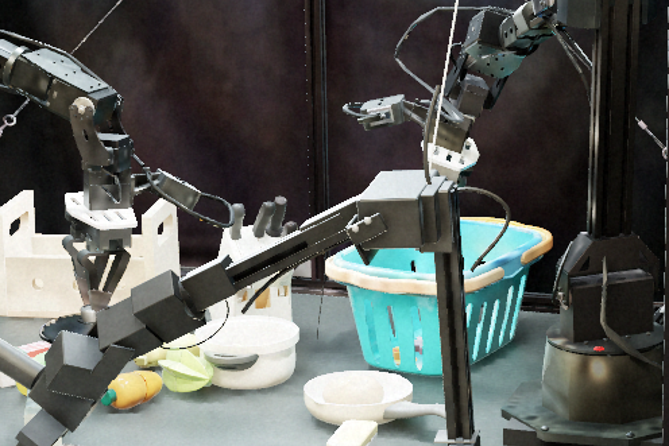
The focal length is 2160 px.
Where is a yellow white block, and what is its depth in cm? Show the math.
Pixel: (352, 435)
Opposite edges: (330, 437), (371, 437)
Size in pixels = 371 - 330 = 41 px
Actual size ~ 4.3 cm
Distance = focal length * actual size / size in pixels = 2160 * 4.3 / 41 = 226.5 cm
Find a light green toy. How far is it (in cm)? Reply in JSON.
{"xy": [202, 372], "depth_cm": 237.9}
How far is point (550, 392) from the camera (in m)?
2.19
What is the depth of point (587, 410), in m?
2.16
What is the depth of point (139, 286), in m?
1.74
